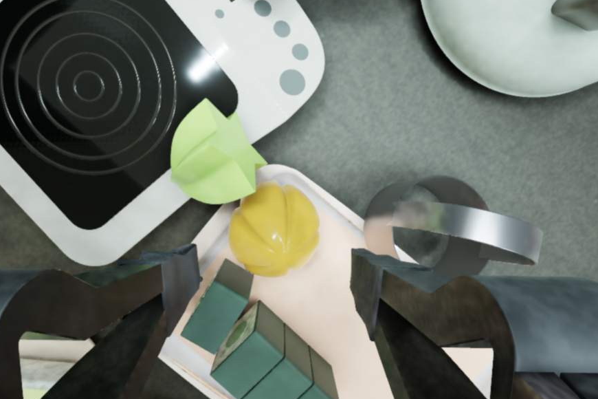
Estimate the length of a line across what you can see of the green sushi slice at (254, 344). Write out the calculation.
Actual size: about 4.9 cm
Edges: (217, 382), (280, 319)
Size in the image = sqrt((280 - 217)^2 + (382 - 319)^2) = 89 px
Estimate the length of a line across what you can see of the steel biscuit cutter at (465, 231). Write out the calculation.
Actual size: about 7.9 cm
Edges: (370, 201), (538, 254)
Size in the image = sqrt((538 - 370)^2 + (254 - 201)^2) = 176 px
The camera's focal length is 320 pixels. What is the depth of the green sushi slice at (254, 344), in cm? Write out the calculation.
Distance = focal length * actual size / size in the image = 320 * 4.9 / 89 = 17.6 cm
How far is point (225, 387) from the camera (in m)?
0.171
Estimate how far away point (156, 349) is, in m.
0.091
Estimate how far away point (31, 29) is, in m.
0.156
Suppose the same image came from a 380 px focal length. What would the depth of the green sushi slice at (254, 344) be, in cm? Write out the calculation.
Distance = focal length * actual size / size in the image = 380 * 4.9 / 89 = 20.9 cm
